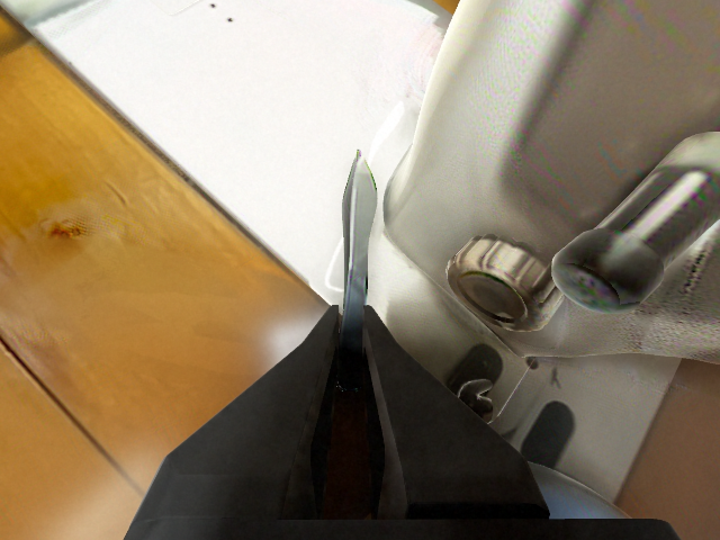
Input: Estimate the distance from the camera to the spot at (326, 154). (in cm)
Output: 14.6
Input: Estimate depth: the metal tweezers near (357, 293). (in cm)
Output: 12.2
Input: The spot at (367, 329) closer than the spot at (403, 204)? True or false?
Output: True
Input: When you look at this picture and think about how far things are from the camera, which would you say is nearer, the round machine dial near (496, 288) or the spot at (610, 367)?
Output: round machine dial near (496, 288)
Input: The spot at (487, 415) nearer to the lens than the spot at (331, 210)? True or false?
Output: True
